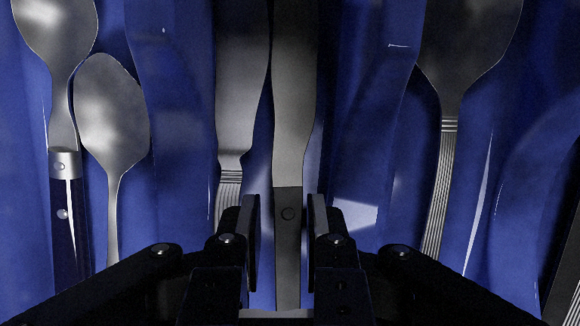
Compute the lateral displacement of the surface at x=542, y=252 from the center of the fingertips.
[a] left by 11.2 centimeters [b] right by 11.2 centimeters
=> b
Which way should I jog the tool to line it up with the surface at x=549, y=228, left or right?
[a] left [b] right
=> b
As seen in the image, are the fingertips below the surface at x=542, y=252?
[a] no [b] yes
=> a
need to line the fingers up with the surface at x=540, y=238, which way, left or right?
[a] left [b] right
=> b
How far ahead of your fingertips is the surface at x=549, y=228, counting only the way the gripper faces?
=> 0.6 centimeters
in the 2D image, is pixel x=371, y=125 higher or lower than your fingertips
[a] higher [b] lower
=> a
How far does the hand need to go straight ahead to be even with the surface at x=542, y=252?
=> 0.6 centimeters
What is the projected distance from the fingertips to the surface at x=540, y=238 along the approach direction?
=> 0.5 centimeters
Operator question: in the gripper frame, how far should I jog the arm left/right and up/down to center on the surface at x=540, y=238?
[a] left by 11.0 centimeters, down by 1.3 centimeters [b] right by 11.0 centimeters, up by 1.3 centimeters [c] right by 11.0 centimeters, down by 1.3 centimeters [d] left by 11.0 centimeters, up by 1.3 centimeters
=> c
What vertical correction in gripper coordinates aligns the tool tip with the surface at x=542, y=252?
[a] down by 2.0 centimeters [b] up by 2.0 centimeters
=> a
